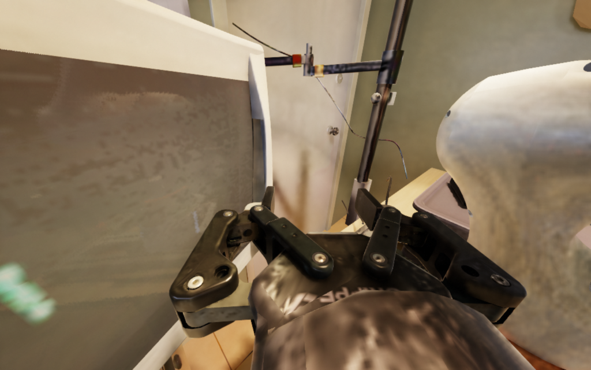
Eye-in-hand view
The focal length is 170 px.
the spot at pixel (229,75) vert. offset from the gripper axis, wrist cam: up: 10.4 cm
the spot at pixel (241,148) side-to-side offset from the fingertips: left: 7.7 cm
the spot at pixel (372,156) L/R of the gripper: right
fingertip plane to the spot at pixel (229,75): 3.5 cm
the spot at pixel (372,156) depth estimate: 55.0 cm
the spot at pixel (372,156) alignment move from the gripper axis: right: 23.9 cm / down: 6.3 cm
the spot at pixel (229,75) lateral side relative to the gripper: left
